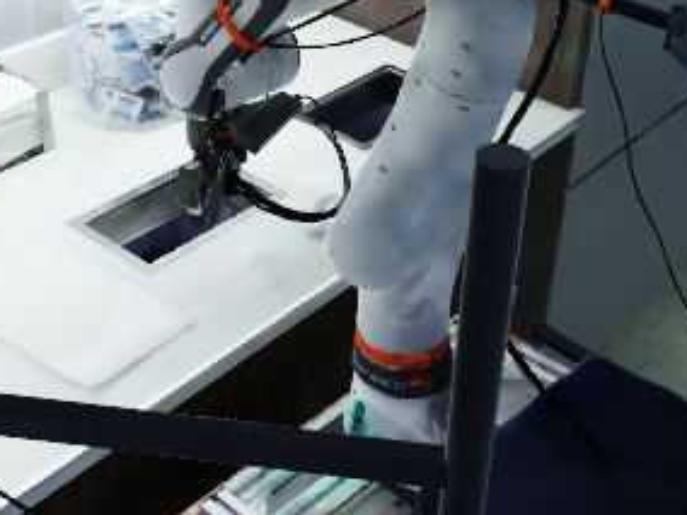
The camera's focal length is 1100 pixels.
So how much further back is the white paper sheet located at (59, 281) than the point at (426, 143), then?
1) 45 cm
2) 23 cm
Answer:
1
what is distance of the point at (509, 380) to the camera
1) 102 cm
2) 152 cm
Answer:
2
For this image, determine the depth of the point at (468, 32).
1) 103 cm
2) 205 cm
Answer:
1
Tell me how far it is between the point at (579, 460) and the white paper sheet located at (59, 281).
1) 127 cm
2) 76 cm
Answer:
2
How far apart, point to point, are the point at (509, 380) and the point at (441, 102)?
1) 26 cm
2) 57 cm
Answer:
2
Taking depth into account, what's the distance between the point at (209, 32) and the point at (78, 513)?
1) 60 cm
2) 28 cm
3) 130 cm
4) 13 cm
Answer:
1
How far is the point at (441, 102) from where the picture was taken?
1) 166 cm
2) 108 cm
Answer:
2
